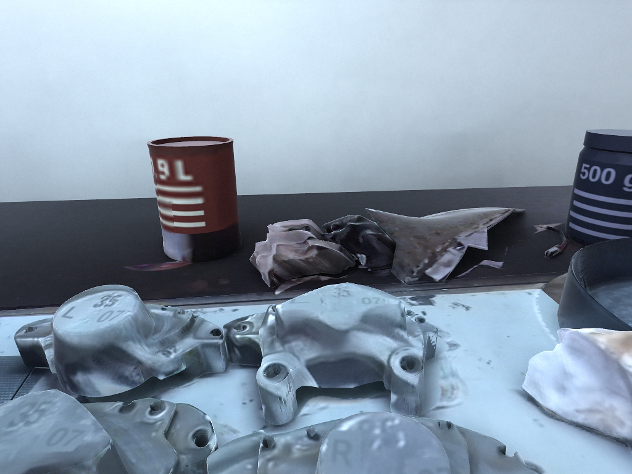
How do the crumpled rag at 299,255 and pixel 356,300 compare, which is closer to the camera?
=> Pixel 356,300.
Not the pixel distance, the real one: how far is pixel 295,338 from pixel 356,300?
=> Around 4.2 centimetres.
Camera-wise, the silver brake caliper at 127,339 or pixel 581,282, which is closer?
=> The silver brake caliper at 127,339.
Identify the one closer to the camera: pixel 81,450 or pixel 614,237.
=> Pixel 81,450.
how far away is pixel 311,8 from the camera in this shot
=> Around 58.1 centimetres.
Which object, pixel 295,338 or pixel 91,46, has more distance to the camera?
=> Pixel 91,46.
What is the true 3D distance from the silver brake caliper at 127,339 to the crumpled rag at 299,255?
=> Around 16.0 centimetres.
